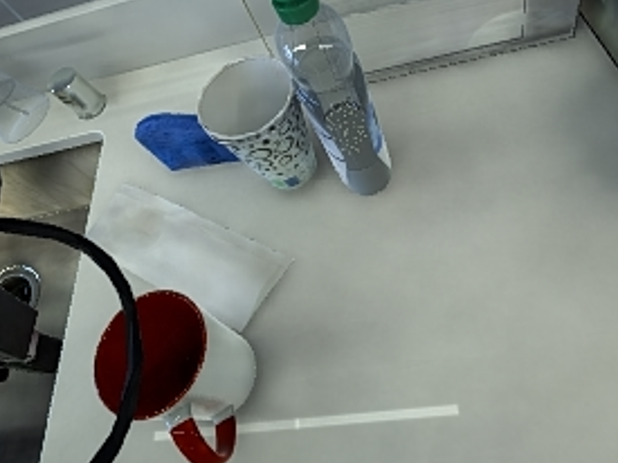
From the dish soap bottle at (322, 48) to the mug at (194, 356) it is 30 cm.
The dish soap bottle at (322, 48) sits 32 cm from the camera.
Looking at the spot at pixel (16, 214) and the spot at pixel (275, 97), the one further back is the spot at pixel (16, 214).
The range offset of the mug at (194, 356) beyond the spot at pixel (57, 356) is 14 cm.
